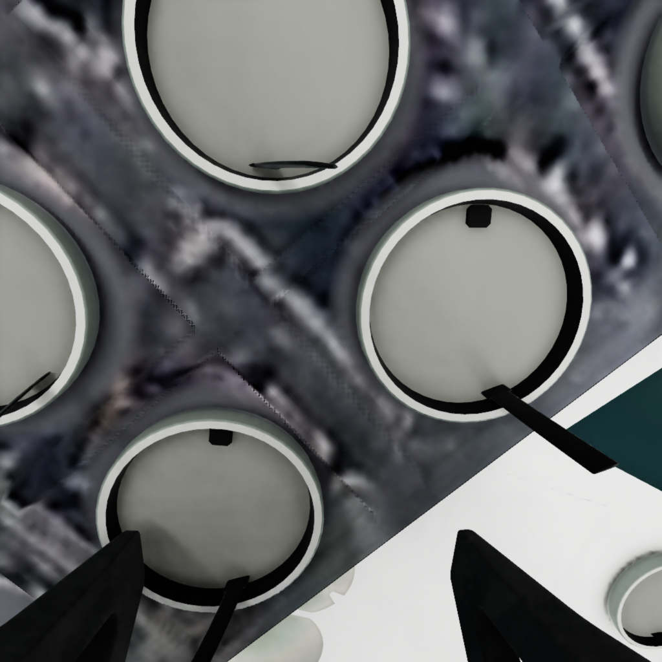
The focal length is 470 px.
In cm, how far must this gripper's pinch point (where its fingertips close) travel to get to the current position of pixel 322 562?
1.5

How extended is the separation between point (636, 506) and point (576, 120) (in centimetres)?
18.9

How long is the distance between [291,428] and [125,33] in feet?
0.26

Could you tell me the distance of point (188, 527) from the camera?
4.13 inches

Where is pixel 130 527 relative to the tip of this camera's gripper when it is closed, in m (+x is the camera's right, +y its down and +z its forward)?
(-0.038, -0.005, 0.002)

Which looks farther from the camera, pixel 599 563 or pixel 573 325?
pixel 599 563

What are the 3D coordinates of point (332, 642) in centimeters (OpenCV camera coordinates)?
(0.1, 14.1, 21.2)

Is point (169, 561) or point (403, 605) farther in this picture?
point (403, 605)

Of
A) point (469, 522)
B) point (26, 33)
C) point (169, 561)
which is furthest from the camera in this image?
point (469, 522)

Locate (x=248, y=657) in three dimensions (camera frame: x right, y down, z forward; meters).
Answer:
(-0.037, 0.146, 0.209)

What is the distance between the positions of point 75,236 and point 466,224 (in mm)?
77

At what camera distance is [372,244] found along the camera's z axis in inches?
3.83

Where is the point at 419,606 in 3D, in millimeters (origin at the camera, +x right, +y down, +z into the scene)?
(40, 124, 211)

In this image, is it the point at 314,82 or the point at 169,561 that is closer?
the point at 314,82

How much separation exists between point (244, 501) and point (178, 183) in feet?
0.23

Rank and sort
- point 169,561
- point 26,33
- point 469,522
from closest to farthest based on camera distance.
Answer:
point 26,33 → point 169,561 → point 469,522

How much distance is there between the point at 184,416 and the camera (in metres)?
0.10

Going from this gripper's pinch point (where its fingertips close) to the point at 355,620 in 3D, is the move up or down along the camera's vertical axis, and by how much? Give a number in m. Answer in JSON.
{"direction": "down", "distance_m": 0.082}

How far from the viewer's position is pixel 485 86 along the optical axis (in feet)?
0.29

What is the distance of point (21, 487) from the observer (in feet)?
0.33

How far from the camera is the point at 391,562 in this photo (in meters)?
0.20

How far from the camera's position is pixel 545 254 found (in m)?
0.10

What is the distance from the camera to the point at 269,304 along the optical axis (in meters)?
0.10

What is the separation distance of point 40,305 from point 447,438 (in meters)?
0.09

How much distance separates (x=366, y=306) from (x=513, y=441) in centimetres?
5.0

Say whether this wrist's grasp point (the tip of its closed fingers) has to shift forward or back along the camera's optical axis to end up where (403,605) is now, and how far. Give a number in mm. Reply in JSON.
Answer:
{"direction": "forward", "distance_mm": 108}

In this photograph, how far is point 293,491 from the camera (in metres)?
0.10
